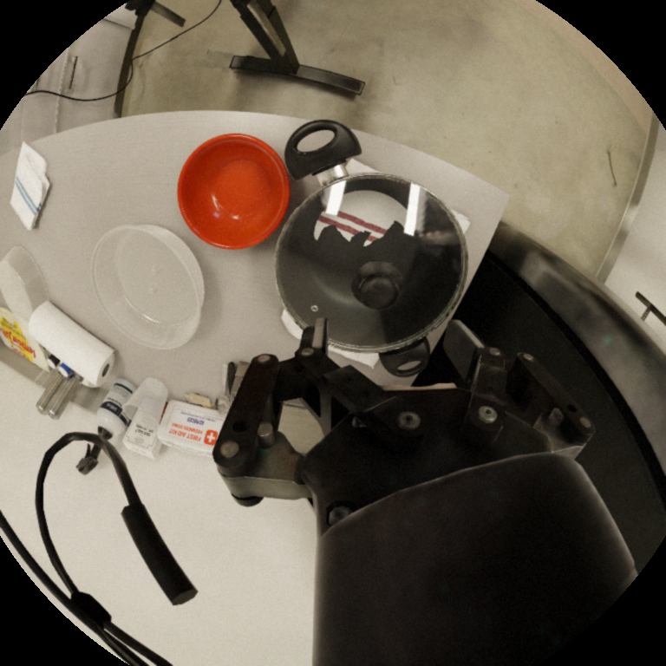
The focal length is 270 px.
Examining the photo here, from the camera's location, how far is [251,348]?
0.54m

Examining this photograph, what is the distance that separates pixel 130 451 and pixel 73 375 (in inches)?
11.52

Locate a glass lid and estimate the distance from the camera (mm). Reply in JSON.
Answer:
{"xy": [360, 278], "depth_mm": 293}

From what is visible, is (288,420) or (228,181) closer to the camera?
(228,181)

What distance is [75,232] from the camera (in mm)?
356

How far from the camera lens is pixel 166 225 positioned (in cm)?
37.6

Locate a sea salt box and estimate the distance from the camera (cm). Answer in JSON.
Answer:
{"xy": [134, 434], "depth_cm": 55.8}

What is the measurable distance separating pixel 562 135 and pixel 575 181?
11.83 inches

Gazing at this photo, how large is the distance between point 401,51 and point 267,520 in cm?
182.1

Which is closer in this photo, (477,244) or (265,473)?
(265,473)

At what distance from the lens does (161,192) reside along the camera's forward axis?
340 millimetres

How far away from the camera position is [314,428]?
0.63 metres

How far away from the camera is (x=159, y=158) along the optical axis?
30.3 cm

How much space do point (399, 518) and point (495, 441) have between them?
5.3cm

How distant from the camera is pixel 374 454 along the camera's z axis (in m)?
0.07

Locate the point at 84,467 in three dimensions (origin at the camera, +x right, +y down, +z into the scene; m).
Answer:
(-0.639, 0.347, 0.415)

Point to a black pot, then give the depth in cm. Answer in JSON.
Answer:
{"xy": [349, 146], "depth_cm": 23.2}

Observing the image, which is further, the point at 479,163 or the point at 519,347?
the point at 479,163

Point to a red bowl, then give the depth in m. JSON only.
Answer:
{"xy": [230, 182], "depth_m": 0.337}

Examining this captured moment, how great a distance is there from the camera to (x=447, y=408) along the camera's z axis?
85mm

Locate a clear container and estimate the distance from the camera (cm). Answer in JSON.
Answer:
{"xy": [153, 297], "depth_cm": 45.9}

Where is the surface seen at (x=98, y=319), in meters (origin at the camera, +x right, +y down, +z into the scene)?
(-0.590, -0.034, 0.494)

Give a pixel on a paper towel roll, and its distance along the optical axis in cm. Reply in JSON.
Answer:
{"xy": [95, 366], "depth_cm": 48.0}
